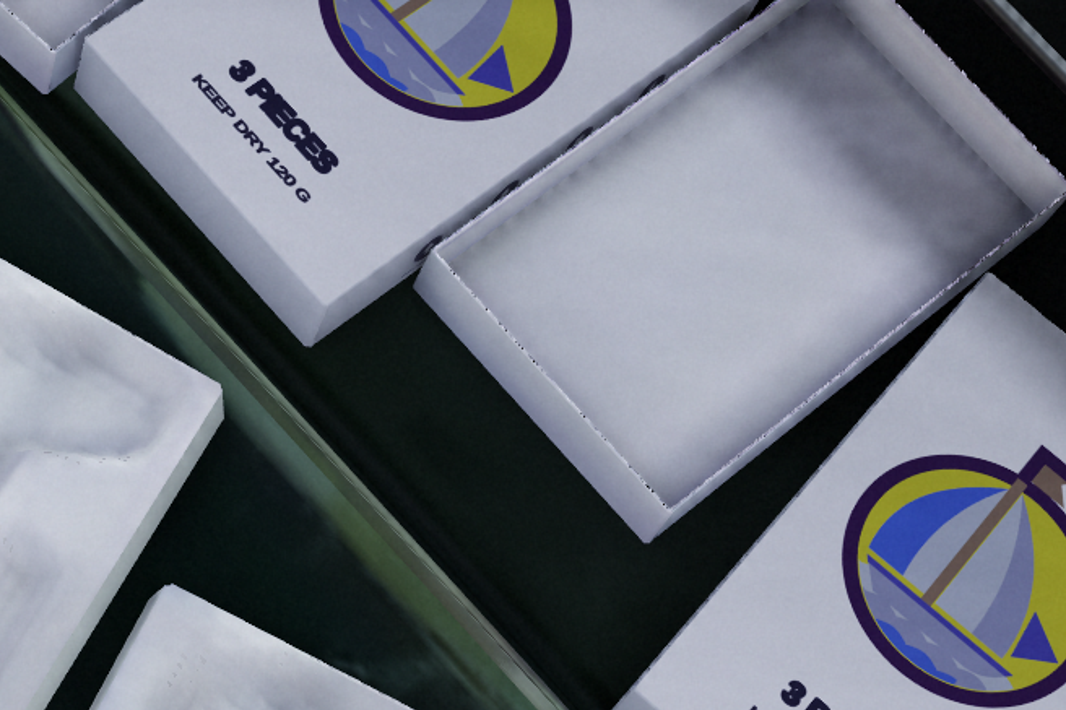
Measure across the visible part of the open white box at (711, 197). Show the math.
Actual span: about 11.2 cm
Opposite edges: (634, 102), (855, 376)
Apparent span = sqrt((855 - 634)^2 + (376 - 102)^2) = 352 px
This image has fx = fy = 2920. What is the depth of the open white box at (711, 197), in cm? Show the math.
Distance = focal length * actual span / apparent span = 2920 * 11.2 / 352 = 92.9 cm
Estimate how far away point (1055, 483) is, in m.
0.877
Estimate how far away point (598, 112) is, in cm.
89.4
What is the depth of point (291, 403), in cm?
87.2
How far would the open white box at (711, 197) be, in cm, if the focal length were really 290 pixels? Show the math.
Distance = focal length * actual span / apparent span = 290 * 11.2 / 352 = 9.2 cm
